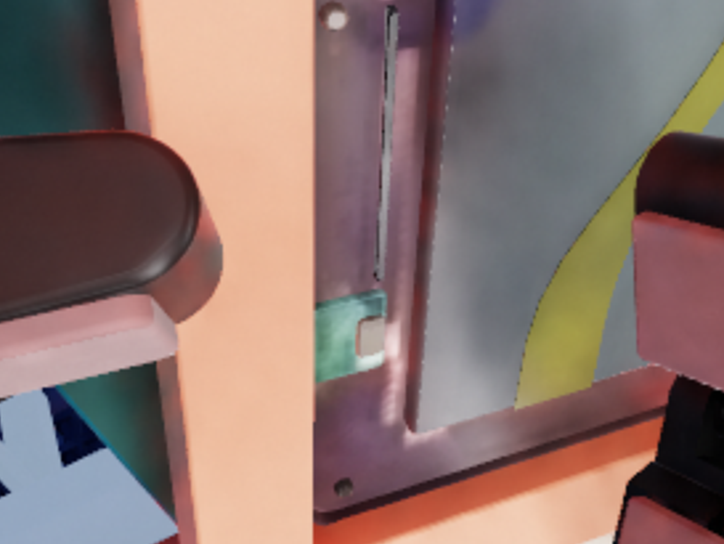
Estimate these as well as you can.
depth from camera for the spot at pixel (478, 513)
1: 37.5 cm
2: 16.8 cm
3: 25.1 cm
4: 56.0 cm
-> 3: 25.1 cm
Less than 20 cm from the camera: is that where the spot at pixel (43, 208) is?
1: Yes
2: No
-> 1: Yes
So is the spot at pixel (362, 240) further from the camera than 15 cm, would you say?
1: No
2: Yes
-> 2: Yes
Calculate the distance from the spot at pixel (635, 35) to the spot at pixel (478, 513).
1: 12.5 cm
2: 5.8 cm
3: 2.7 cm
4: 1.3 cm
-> 1: 12.5 cm
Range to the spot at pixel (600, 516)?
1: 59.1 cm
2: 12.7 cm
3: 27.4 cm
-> 3: 27.4 cm
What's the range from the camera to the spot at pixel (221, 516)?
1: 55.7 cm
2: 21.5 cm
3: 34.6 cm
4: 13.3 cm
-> 2: 21.5 cm
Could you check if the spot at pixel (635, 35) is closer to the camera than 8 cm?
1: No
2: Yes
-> 1: No
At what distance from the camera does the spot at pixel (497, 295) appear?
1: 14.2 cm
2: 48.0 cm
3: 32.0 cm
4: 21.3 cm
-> 4: 21.3 cm
